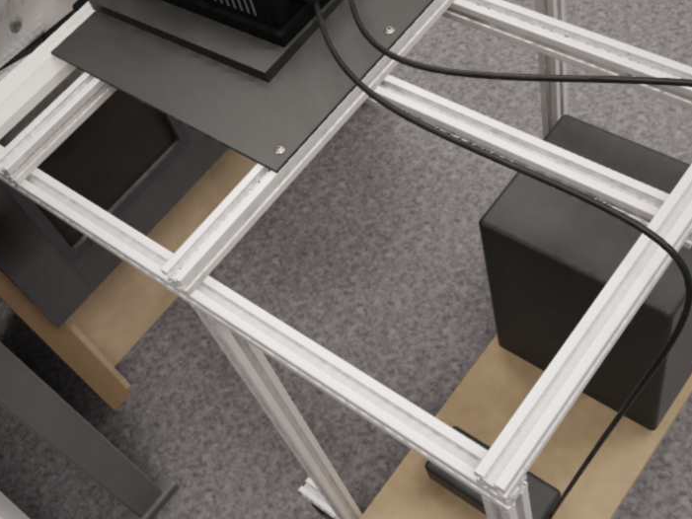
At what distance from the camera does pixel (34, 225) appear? 102.9 cm
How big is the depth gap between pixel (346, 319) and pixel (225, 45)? 57.4 cm
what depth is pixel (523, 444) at 51.8 cm
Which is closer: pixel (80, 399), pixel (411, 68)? pixel (80, 399)
